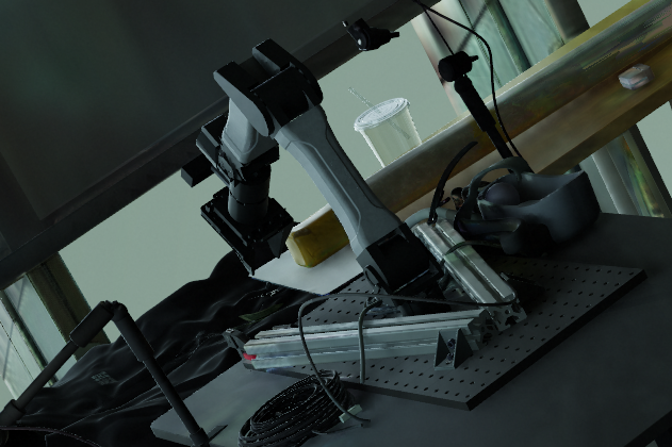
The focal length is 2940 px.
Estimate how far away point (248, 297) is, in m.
4.408
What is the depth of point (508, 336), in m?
3.698
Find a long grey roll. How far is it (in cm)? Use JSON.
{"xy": [618, 50], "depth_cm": 462.7}
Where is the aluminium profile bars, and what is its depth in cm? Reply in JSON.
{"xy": [411, 332], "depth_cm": 376.2}
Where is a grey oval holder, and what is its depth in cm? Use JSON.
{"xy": [548, 209], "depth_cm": 391.5}
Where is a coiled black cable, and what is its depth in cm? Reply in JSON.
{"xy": [306, 388], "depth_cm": 379.9}
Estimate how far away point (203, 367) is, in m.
4.220
